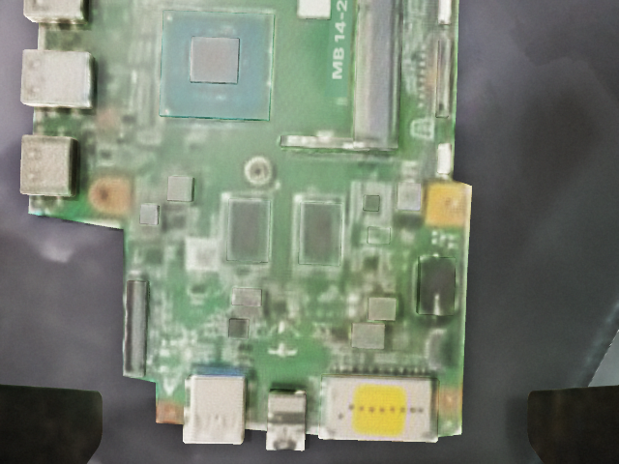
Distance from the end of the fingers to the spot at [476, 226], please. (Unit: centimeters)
6.2 cm

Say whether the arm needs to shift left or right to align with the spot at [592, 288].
right

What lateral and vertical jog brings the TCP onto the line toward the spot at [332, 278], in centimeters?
right: 0.5 cm; up: 2.5 cm

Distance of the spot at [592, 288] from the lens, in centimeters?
12.3 cm

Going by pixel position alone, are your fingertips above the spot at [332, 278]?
no

